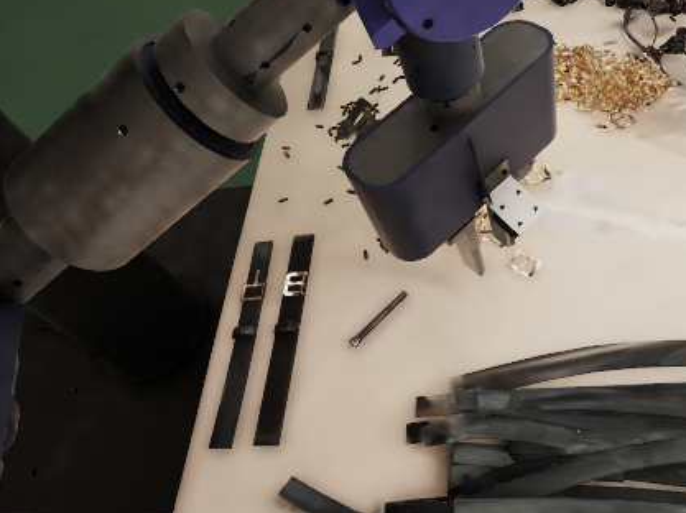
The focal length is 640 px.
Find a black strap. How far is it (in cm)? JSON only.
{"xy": [273, 420], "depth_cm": 51.7}
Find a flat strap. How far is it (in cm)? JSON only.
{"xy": [323, 73], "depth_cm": 76.2}
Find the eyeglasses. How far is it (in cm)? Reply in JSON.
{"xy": [642, 25], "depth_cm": 68.0}
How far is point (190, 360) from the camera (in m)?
1.01
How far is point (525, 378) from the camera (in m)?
0.49
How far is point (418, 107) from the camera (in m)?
0.40
